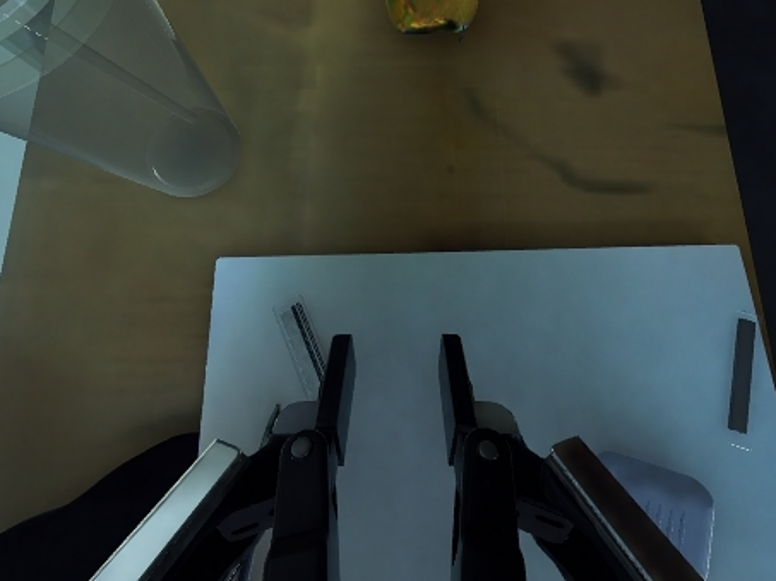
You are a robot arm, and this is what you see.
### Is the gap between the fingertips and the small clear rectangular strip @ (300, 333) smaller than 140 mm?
yes

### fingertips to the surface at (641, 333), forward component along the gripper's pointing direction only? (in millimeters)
41 mm

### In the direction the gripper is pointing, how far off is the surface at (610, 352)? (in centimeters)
3.5 cm

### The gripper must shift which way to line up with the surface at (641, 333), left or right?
right

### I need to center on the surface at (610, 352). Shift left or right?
right

